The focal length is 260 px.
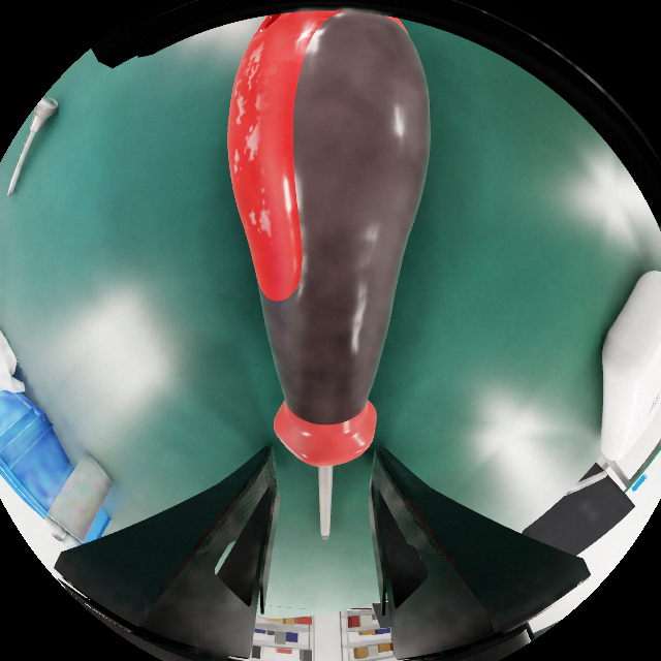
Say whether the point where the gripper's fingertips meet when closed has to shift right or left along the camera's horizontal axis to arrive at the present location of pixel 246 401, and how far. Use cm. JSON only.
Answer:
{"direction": "left", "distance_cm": 2.4}

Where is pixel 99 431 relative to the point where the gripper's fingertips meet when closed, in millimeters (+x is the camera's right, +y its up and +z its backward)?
(-120, -4, -1)

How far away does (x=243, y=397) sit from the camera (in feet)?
0.254

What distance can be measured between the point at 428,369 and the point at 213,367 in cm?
6.7

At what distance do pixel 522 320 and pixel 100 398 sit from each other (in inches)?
6.76

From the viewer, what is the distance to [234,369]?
0.073 metres

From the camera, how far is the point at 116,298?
63mm

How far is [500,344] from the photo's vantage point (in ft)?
0.237

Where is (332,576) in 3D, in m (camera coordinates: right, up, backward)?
(0.002, -0.263, -0.183)

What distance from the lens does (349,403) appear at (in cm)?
4.9

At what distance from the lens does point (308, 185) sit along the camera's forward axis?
26 mm

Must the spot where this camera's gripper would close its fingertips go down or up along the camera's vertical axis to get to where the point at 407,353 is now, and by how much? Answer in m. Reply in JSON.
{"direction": "up", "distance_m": 0.043}

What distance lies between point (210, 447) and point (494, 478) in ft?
0.488

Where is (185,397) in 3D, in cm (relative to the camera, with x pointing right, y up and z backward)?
(-5.1, -2.3, -7.8)

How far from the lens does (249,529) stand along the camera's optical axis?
64 millimetres

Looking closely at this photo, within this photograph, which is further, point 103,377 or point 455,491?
point 455,491

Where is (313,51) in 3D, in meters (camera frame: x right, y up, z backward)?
(-0.002, 0.033, -0.017)

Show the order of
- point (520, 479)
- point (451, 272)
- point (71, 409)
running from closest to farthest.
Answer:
point (451, 272) → point (71, 409) → point (520, 479)

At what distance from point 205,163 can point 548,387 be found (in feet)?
0.490

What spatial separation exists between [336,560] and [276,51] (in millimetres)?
262

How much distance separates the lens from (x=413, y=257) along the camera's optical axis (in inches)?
2.41

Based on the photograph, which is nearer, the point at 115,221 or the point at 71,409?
the point at 115,221

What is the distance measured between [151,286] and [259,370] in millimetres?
42

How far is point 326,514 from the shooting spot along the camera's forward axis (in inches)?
3.60

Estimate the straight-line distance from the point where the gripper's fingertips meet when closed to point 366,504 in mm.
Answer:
47

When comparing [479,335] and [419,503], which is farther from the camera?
[479,335]

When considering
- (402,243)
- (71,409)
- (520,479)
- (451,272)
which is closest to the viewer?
(402,243)
